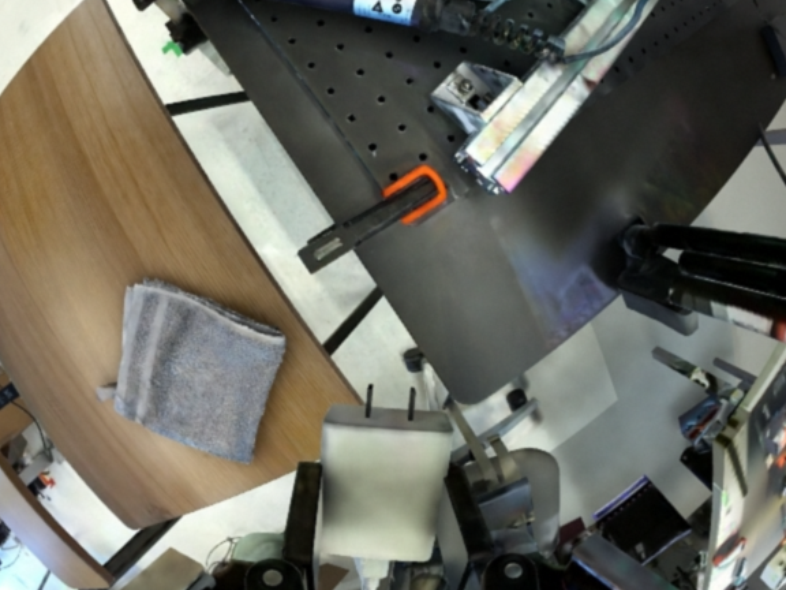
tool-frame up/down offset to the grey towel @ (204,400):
down by 12 cm
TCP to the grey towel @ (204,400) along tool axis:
23 cm
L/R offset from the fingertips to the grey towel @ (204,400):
left by 16 cm
